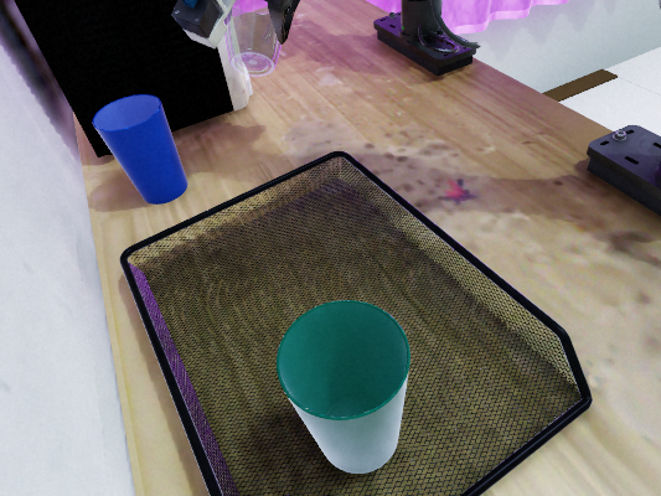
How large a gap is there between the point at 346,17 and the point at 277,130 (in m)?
0.393

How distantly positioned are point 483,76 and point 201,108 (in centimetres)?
41.2

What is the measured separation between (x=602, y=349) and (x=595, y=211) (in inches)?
6.41

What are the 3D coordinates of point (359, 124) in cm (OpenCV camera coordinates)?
(3.9, -16.8, 62.7)

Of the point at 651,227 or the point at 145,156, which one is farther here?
the point at 145,156

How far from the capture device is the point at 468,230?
0.467 meters

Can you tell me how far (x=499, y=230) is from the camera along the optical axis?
18.16 inches

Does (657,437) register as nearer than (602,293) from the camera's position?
Yes

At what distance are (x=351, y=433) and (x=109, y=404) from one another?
0.228 metres

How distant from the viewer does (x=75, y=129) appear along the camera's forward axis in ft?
2.415

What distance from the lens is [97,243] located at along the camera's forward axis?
52.6 cm

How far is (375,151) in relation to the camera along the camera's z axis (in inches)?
22.81

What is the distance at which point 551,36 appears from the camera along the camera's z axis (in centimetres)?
173.3

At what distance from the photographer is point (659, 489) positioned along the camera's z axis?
292mm

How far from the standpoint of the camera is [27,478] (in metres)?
0.228

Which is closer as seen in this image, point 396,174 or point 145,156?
point 145,156

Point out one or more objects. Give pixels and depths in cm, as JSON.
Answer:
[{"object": "green cup", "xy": [362, 409], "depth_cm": 34.4}, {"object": "blue plastic cup", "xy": [125, 117], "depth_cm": 53.8}]

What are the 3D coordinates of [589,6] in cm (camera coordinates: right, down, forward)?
(97.1, -90.4, 172.4)
